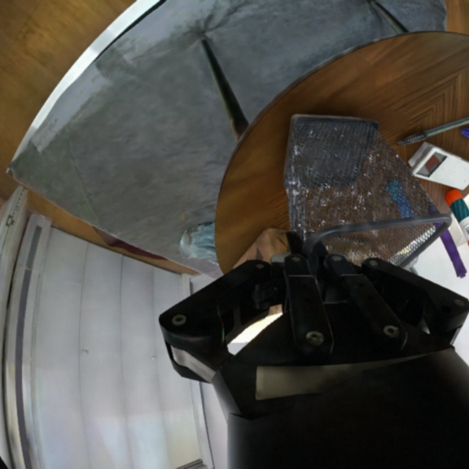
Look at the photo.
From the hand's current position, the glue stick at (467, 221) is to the right.
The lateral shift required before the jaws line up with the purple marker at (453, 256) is 252 mm right.
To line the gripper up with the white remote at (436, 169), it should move 177 mm right and 49 mm up.
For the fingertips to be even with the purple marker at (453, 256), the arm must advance 103 mm.
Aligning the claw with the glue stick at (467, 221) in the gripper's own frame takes 269 mm right and 16 mm down.
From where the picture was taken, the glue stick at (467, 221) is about 276 mm away.
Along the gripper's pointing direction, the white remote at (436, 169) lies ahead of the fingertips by 94 mm.
